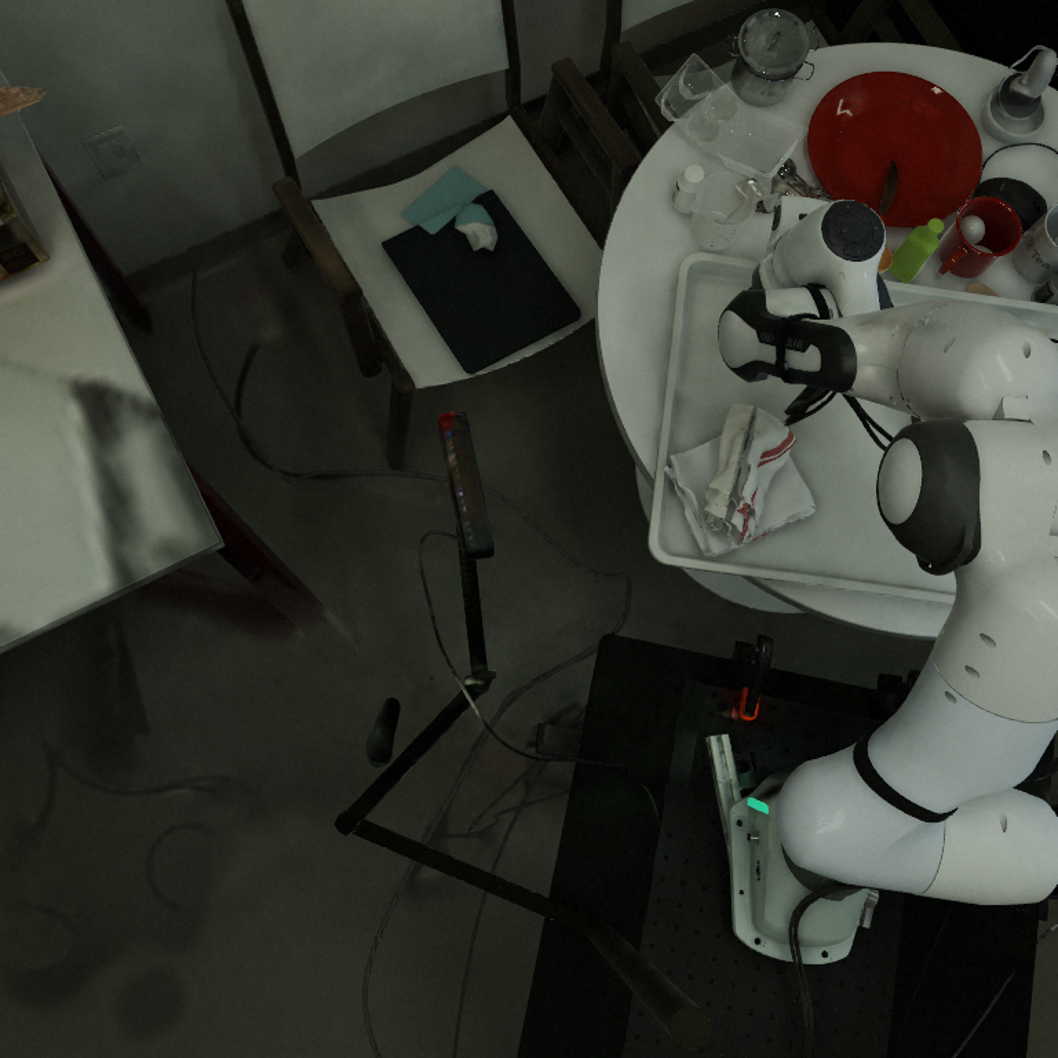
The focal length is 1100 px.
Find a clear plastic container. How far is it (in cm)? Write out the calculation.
Position in the image: (758, 148)
Edge pixels: (669, 82), (786, 160)
Size in the image = √((786 - 669)² + (160 - 82)²) = 141 px
Actual size ≈ 20.2 cm
Depth = focal length · actual size / size in the image = 1100 · 20.2 / 141 = 157.6 cm
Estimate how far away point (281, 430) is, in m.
2.24
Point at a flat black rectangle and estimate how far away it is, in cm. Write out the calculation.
Position in the image: (470, 302)
Edge pixels: (427, 315), (532, 246)
Size in the image = √((532 - 427)² + (315 - 246)²) = 126 px
Actual size ≈ 22.6 cm
Depth = focal length · actual size / size in the image = 1100 · 22.6 / 126 = 197.3 cm
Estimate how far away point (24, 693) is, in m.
2.09
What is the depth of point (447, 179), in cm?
199.5
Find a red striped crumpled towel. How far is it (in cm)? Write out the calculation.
Position in the image: (728, 507)
Edge pixels: (715, 530), (767, 413)
Size in the image = √((767 - 715)² + (530 - 413)²) = 128 px
Actual size ≈ 16.4 cm
Depth = focal length · actual size / size in the image = 1100 · 16.4 / 128 = 140.9 cm
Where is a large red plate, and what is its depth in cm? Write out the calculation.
Position in the image: (846, 156)
Edge pixels: (815, 107), (975, 187)
Size in the image = √((975 - 815)² + (187 - 107)²) = 179 px
Actual size ≈ 25.8 cm
Depth = focal length · actual size / size in the image = 1100 · 25.8 / 179 = 158.5 cm
